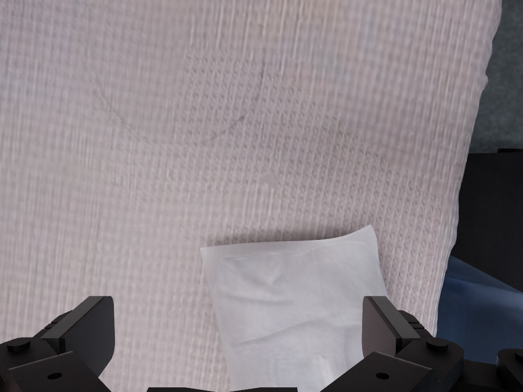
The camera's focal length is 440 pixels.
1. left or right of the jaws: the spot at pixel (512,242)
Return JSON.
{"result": "right"}
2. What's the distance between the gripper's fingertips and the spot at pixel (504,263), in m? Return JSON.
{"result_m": 0.417}
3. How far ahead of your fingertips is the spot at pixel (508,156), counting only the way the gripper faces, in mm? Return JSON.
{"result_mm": 334}
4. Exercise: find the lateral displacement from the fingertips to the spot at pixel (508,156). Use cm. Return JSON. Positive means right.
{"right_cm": 28.0}
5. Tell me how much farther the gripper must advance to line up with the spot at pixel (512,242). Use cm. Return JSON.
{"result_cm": 30.5}
